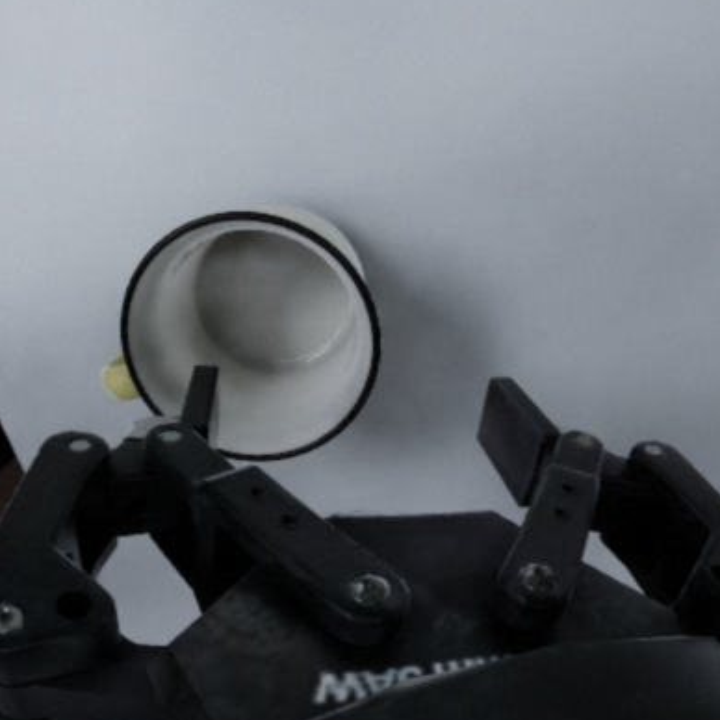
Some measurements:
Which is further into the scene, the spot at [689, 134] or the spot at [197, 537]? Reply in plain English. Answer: Probably the spot at [689, 134].
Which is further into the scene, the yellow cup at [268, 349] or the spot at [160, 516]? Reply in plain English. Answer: Probably the yellow cup at [268, 349].
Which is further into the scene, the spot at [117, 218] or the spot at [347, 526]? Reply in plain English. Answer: Probably the spot at [117, 218].
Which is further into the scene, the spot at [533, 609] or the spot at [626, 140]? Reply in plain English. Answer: Probably the spot at [626, 140].
